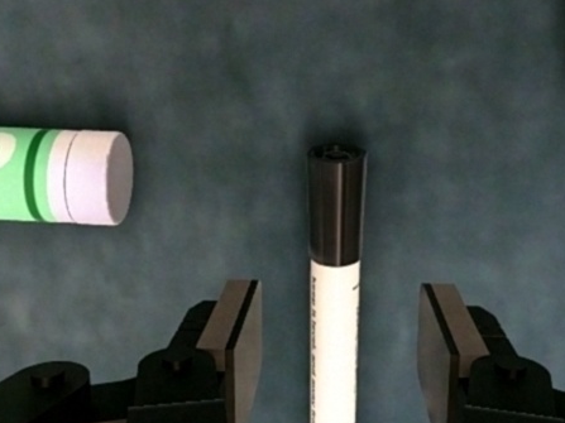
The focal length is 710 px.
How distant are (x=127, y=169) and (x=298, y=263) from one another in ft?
0.187

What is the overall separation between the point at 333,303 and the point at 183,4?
9.1cm

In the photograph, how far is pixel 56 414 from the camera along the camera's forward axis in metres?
0.103

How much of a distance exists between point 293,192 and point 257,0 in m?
0.054

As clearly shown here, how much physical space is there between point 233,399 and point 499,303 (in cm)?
11.7

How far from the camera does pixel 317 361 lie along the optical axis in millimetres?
211

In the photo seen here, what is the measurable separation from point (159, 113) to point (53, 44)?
3.3 cm

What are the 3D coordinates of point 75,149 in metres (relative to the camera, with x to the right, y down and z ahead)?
(-0.053, -0.016, 0.183)

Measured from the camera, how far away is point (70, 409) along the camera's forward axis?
10.5cm

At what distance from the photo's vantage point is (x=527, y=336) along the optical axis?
0.713 feet

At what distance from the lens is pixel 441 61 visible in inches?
7.36

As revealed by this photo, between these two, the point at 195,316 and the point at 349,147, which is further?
the point at 349,147

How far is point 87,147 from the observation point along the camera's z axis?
18.3 centimetres

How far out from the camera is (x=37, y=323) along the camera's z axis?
22.8cm

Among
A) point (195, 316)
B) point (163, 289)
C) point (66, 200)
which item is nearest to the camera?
point (195, 316)

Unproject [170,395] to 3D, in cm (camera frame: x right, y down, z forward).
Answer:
(-1.6, 2.6, 10.4)

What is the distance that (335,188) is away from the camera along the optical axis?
0.612 ft

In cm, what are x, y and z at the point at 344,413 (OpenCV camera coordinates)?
(1.9, 6.1, 21.7)

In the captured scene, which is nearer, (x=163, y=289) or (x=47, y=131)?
(x=47, y=131)

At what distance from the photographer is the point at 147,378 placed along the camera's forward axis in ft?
0.358

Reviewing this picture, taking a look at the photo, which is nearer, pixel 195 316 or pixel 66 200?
pixel 195 316

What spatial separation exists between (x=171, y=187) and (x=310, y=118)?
45 mm

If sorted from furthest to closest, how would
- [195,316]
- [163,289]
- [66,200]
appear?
[163,289] > [66,200] > [195,316]
